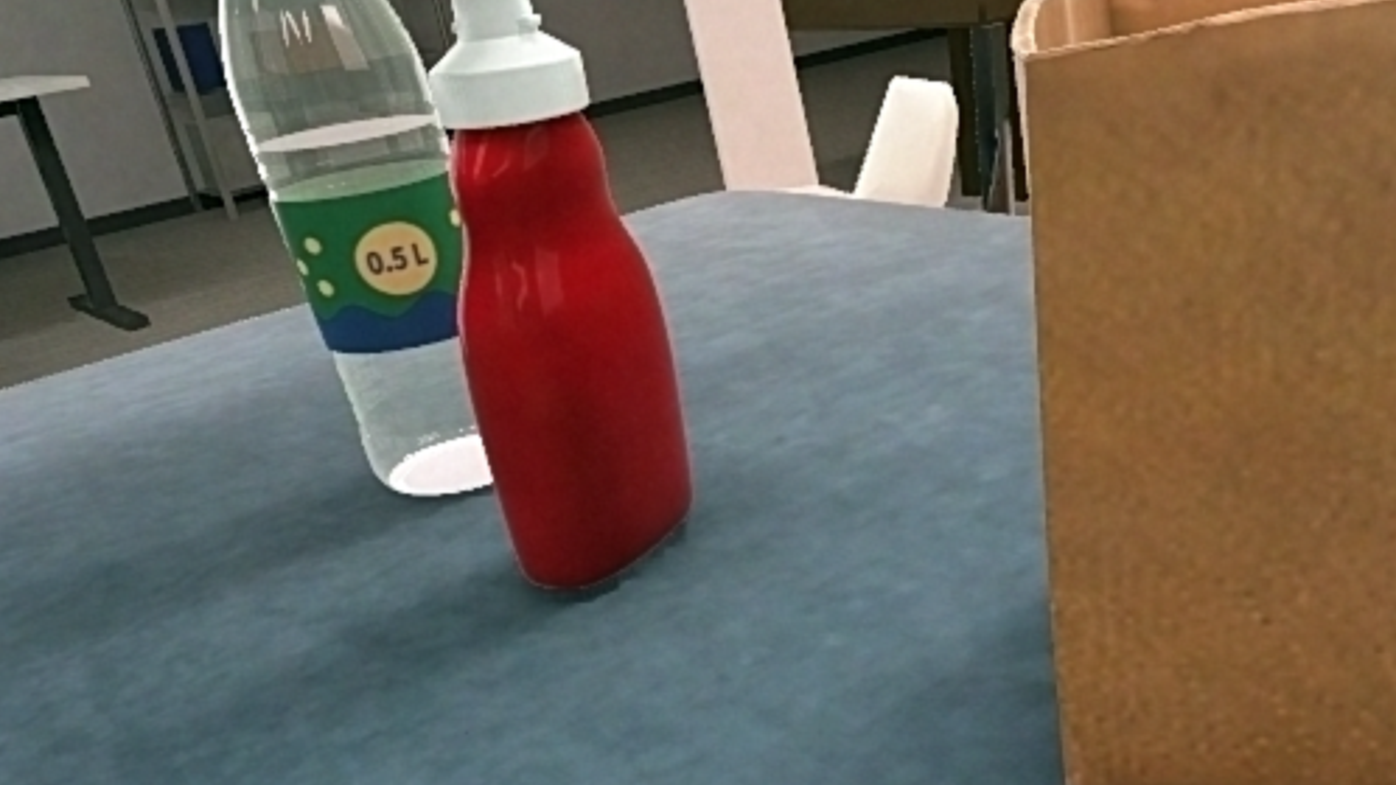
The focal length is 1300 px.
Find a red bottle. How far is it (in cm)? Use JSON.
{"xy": [534, 371], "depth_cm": 37.0}
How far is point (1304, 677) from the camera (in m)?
0.258
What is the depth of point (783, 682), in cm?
34.5
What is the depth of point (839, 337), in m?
0.614
